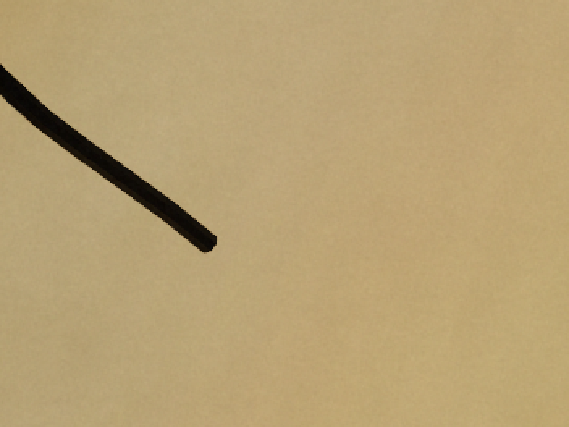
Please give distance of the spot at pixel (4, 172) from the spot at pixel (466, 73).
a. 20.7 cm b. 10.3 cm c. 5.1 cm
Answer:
b.
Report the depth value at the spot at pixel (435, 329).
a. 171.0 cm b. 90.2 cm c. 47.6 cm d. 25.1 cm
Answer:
b.
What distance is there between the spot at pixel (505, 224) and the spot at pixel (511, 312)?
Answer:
2.7 cm
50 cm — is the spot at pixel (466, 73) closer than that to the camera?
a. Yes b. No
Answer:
b.
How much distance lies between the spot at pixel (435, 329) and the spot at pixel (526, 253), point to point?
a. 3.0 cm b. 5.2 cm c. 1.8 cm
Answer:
a.
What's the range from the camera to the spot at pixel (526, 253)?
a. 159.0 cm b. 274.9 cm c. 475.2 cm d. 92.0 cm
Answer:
d.
